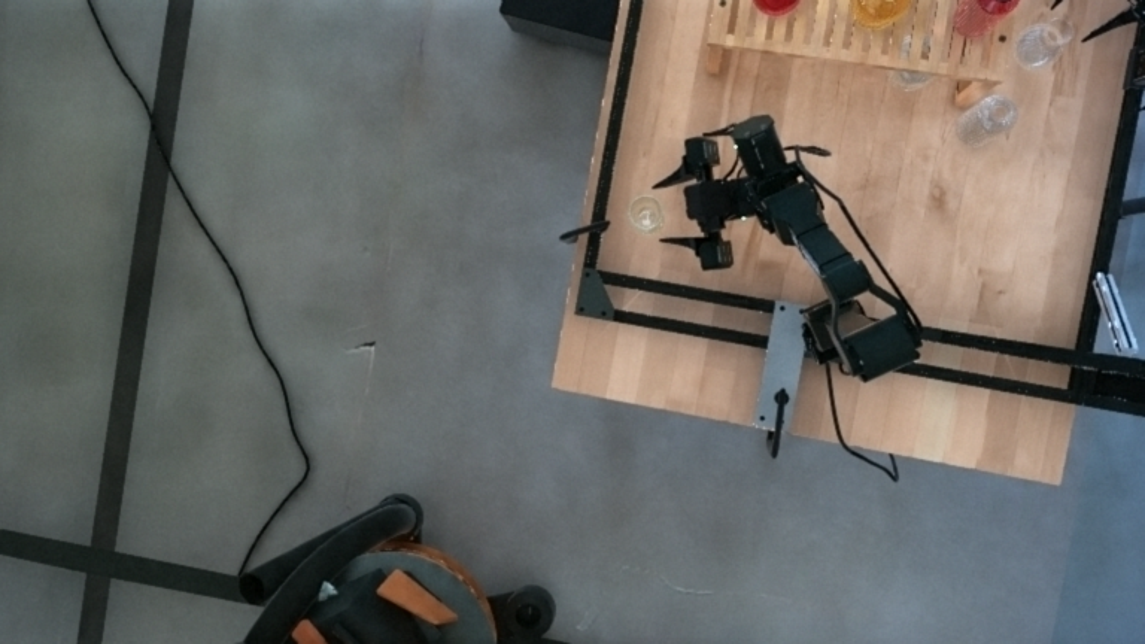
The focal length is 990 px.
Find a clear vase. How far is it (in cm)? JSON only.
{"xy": [1041, 51], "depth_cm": 139.7}
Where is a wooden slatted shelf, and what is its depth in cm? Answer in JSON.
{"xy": [995, 64], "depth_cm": 131.2}
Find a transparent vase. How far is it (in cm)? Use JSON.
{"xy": [649, 219], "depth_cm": 152.3}
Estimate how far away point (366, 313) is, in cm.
235.4
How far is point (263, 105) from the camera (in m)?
2.376
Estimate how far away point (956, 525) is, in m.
2.212
